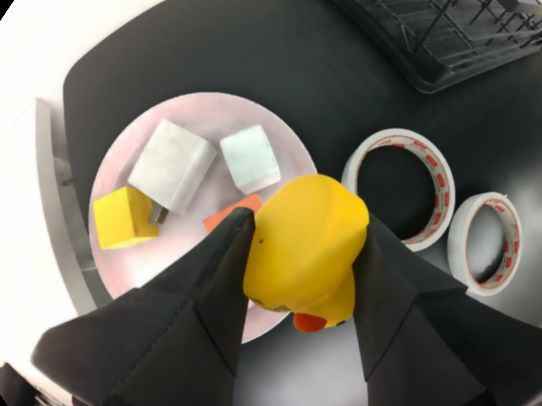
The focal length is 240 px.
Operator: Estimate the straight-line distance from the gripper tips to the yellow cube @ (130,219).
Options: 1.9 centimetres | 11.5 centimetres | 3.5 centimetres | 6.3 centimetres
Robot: 11.5 centimetres
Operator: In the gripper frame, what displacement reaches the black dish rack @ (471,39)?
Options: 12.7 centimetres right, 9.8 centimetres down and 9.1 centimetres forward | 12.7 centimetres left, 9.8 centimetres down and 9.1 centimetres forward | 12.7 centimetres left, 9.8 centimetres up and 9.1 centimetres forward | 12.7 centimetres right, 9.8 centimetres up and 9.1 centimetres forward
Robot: 12.7 centimetres right, 9.8 centimetres up and 9.1 centimetres forward
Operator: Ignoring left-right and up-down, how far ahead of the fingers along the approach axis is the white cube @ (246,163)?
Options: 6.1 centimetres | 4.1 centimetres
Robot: 6.1 centimetres
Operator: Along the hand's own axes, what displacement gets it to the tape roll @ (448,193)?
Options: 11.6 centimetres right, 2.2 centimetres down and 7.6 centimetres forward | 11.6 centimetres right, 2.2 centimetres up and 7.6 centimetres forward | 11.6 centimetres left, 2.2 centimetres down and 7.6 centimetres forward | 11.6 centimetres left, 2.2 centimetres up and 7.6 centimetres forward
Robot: 11.6 centimetres right, 2.2 centimetres down and 7.6 centimetres forward
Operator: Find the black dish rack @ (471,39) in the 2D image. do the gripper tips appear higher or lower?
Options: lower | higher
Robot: lower
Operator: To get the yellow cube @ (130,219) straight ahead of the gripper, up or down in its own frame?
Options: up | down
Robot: down
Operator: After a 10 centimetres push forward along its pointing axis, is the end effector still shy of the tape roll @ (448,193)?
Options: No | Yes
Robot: No
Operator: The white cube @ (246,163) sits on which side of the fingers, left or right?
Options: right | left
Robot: left
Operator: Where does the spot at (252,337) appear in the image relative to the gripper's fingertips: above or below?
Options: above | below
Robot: below
